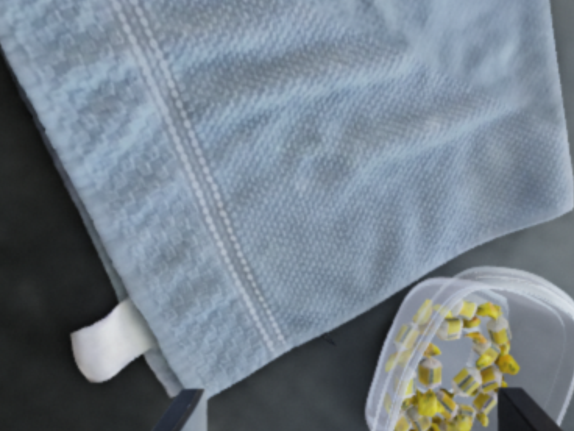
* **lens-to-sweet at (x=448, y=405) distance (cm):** 41.6
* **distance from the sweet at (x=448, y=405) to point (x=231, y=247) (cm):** 22.6
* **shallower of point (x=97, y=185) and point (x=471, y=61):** point (x=97, y=185)
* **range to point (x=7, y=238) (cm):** 28.1
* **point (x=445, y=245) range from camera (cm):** 38.3
